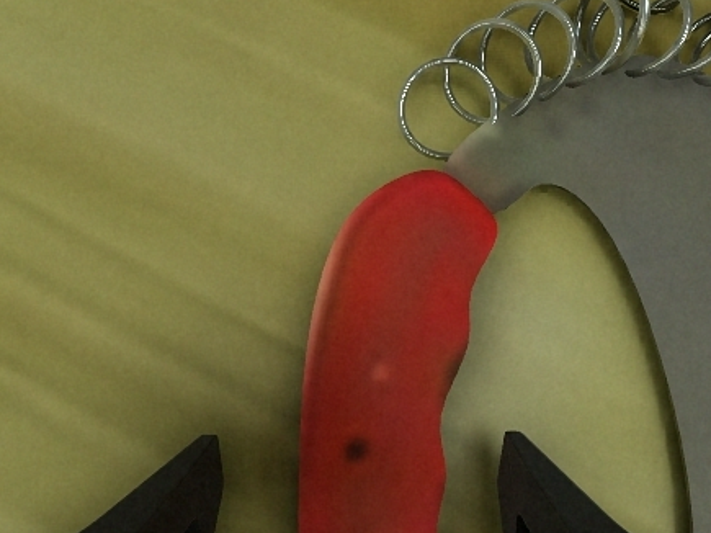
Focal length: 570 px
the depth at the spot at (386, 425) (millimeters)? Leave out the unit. 115
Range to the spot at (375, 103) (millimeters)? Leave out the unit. 140
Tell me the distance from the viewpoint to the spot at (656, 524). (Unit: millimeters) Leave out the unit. 119
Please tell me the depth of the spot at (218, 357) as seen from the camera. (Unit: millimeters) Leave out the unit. 129
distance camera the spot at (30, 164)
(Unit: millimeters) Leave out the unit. 139
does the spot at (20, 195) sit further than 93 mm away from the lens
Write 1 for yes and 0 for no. 1
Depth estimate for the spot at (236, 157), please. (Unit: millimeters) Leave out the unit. 138
